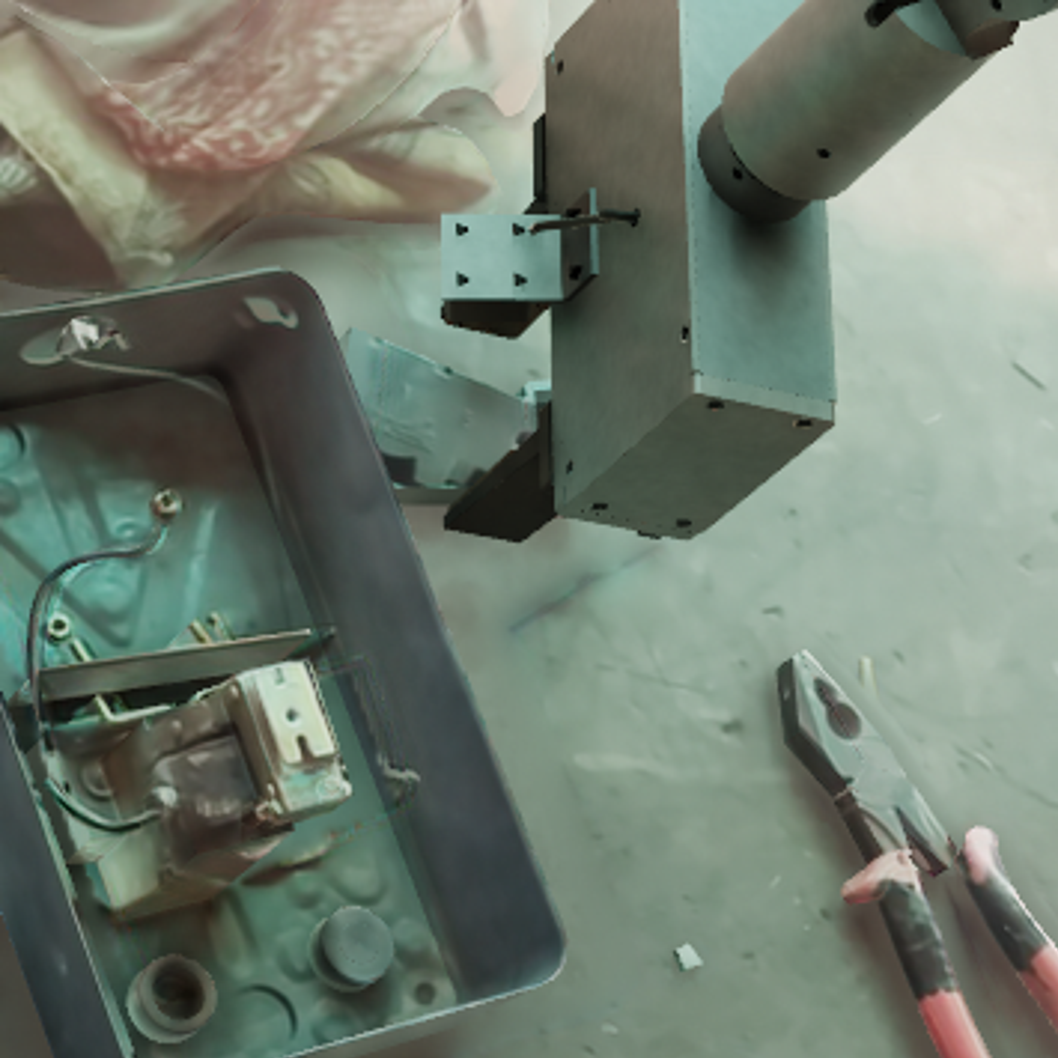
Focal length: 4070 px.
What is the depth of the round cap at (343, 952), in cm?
119.7
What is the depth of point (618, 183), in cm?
112.6
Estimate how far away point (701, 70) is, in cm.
110.4
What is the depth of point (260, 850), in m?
1.119
